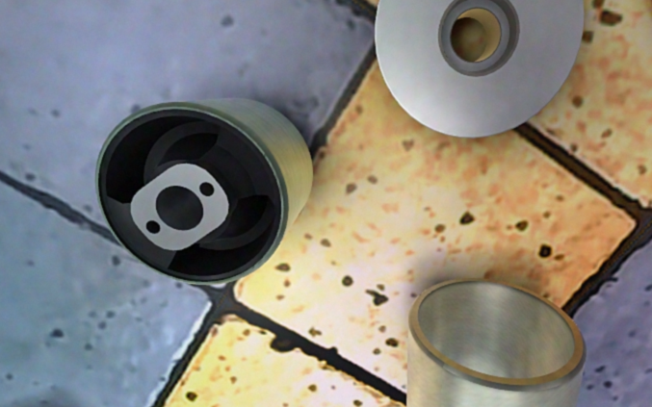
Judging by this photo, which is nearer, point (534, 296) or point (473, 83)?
point (473, 83)

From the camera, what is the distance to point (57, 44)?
0.542 ft

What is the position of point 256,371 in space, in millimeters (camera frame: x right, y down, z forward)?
(-36, 94, 208)

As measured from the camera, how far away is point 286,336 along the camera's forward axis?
0.198 meters

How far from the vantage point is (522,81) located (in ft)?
0.390

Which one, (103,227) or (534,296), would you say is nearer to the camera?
(534,296)

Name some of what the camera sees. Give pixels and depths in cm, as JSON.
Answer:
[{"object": "greenish-grey cylinder", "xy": [181, 193], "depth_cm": 12.9}]

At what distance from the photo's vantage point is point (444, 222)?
163mm

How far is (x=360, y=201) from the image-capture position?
0.167 meters

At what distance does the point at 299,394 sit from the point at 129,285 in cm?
11.0

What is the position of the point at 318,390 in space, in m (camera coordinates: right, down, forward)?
(-0.002, 0.106, 0.207)

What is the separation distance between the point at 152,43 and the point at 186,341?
0.494 feet

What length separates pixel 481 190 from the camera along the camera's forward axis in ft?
0.510

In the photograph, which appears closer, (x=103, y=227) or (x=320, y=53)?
(x=320, y=53)

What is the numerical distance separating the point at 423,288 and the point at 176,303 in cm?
13.0

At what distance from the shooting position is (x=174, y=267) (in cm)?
13.2

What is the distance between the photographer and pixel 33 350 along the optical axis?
0.734ft

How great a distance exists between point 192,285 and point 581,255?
0.198 meters
